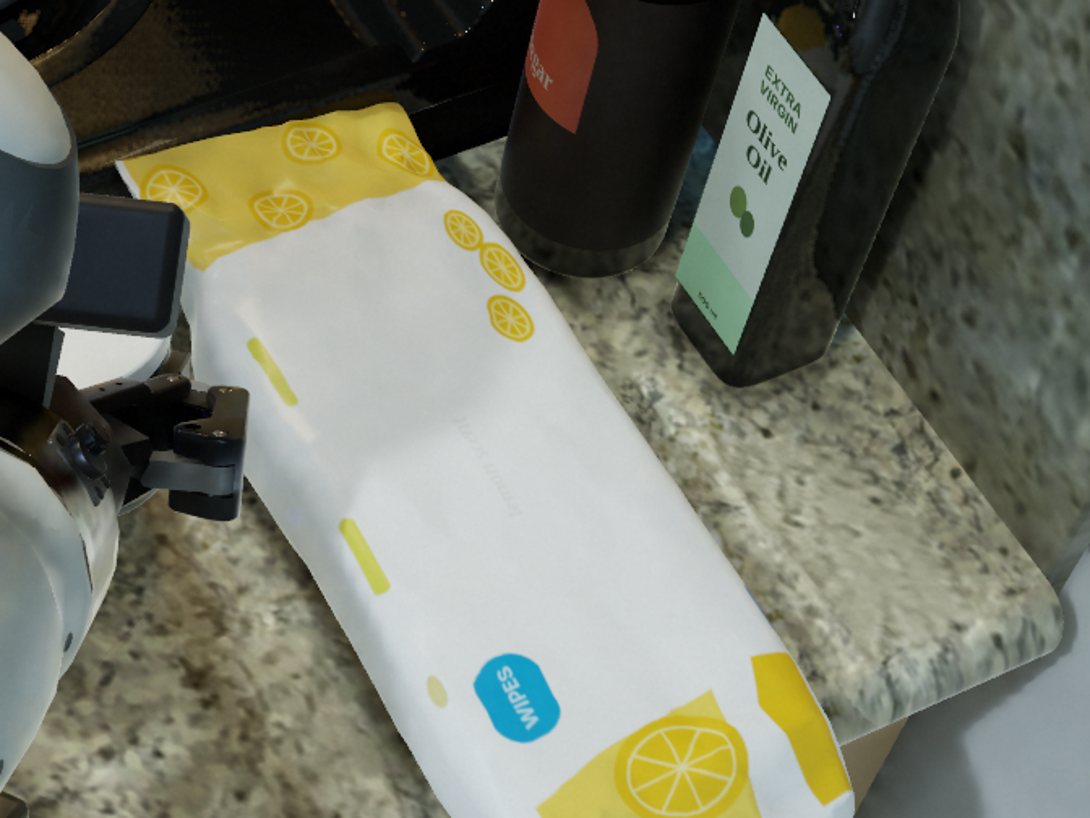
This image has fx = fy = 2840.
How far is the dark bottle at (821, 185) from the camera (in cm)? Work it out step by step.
Actual size ≈ 6.5 cm
Endpoints: (717, 150), (887, 208)
Apparent size = √((887 - 717)² + (208 - 150)²) = 180 px
Distance from the camera = focal length · actual size / apparent size = 2840 · 6.5 / 180 = 102.6 cm
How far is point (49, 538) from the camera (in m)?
0.753
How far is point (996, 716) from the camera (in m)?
1.163
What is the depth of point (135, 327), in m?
0.788
